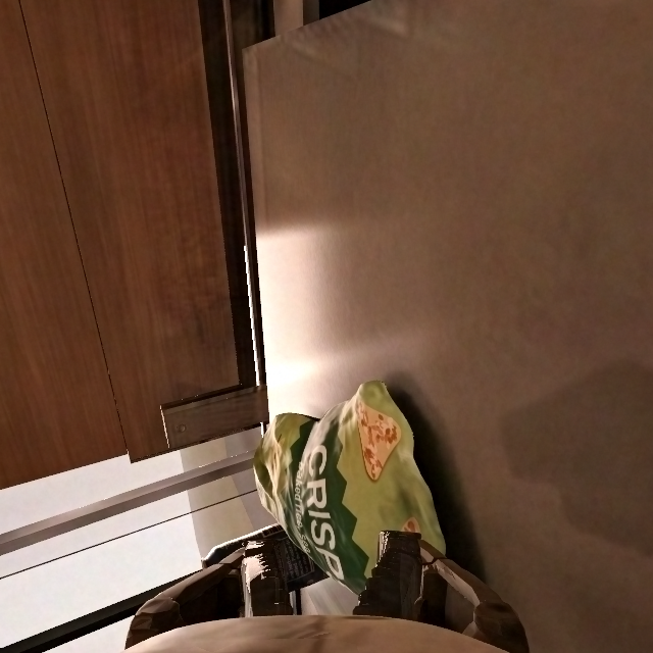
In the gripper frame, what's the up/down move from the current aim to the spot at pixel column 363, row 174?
up: 191 mm
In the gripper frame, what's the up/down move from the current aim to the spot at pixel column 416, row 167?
up: 174 mm
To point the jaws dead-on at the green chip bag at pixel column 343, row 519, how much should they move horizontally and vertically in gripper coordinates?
right: 8 mm, down: 13 mm
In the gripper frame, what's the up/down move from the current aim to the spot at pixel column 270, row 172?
up: 256 mm
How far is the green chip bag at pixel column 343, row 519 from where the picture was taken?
around 283 mm
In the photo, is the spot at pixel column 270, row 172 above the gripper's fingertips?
yes
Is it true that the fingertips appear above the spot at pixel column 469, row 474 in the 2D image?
no
